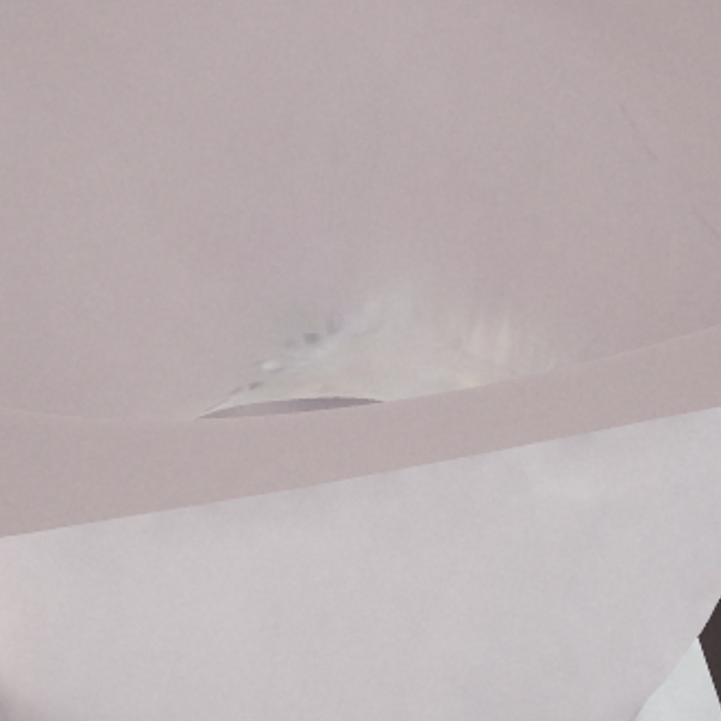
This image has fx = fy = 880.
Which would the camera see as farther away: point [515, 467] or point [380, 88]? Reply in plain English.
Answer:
Of point [515, 467] and point [380, 88], the more remote from the camera is point [380, 88].
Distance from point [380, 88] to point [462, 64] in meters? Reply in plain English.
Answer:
The actual distance between point [462, 64] and point [380, 88] is close to 0.012 metres.
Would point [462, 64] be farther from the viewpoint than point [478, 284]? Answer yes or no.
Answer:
no
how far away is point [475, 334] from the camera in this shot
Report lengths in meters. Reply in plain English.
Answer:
The camera sees point [475, 334] at a depth of 0.140 metres.
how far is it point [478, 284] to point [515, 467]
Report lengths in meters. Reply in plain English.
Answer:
Between point [478, 284] and point [515, 467], the distance is 0.094 metres.
